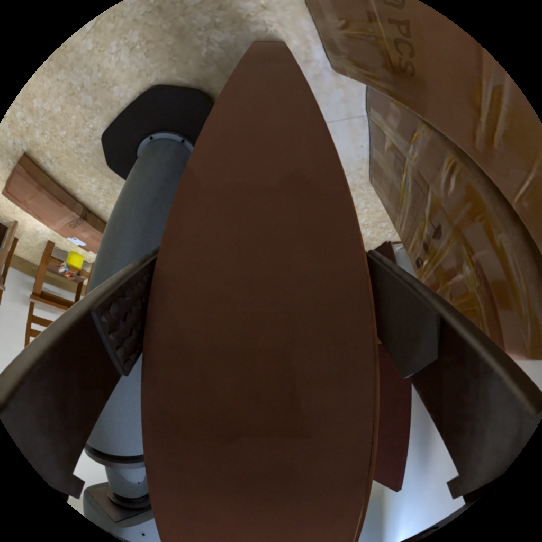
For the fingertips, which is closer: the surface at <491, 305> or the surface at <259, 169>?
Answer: The surface at <259, 169>
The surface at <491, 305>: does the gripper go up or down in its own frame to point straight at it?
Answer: Down
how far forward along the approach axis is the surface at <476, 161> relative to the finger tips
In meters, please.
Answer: 0.097 m
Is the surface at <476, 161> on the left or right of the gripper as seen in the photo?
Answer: Right
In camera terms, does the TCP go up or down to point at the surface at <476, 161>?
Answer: Up
